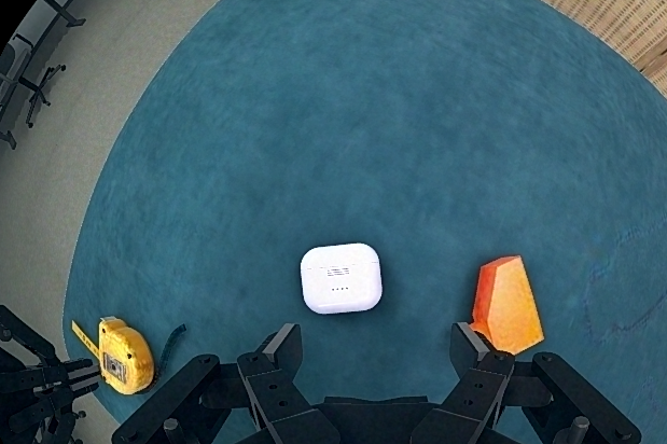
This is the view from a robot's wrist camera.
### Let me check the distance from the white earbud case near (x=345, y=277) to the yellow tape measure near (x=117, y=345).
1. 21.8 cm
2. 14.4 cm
1

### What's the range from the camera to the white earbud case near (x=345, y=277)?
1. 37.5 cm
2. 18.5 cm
2

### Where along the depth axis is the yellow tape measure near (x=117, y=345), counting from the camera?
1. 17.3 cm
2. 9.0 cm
1

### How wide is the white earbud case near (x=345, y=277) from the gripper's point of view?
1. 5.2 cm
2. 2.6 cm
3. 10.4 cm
1

